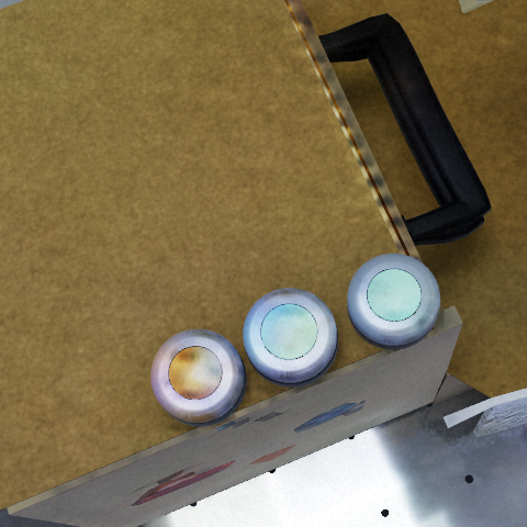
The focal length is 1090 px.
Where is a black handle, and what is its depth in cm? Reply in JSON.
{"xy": [441, 163], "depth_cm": 94.2}
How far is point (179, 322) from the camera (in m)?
0.878
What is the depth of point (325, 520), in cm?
122.4
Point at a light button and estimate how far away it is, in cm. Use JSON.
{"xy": [206, 405], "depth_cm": 81.9}
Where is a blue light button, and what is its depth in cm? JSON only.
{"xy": [313, 359], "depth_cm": 81.7}
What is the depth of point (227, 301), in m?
0.877
